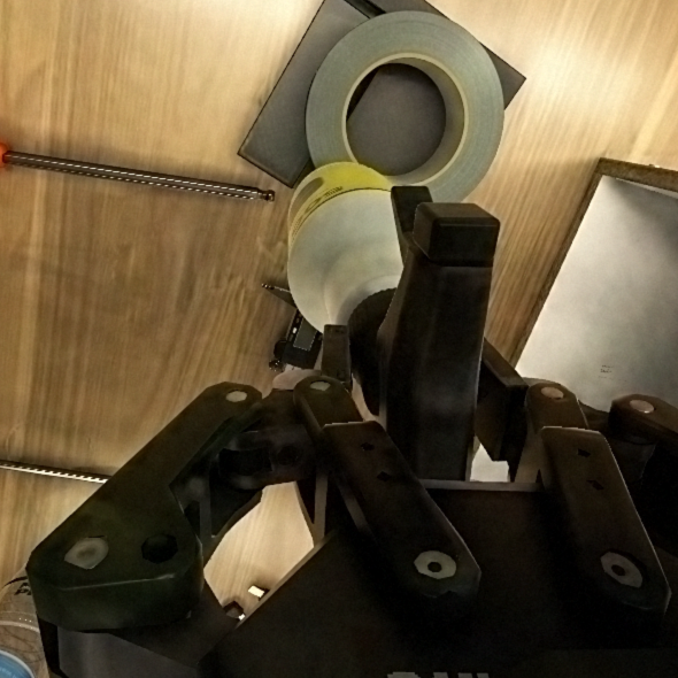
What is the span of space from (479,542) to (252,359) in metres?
0.414

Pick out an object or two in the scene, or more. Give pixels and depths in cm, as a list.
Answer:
- grey-green tape roll (434, 36): 33.4 cm

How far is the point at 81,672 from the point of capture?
0.079m

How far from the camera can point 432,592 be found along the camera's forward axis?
0.072 m

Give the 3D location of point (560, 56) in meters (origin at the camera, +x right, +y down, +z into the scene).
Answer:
(0.163, -0.208, 0.412)

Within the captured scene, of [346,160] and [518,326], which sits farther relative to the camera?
[518,326]

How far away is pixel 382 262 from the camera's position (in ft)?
0.611

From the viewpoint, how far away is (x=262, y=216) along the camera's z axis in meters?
0.443

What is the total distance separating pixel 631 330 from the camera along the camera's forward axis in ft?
1.598

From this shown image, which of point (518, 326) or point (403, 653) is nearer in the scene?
point (403, 653)

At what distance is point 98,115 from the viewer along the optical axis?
1.329 feet

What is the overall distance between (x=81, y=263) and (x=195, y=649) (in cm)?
43.0

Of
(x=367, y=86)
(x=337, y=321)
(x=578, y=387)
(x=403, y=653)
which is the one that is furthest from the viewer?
(x=578, y=387)

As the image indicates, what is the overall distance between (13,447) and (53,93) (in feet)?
1.025

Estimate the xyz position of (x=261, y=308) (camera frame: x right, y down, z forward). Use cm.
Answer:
(-6.6, -2.6, 47.3)

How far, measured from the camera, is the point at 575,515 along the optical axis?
0.086 m

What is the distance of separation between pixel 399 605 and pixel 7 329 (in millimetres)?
486

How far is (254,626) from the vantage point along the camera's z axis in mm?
73
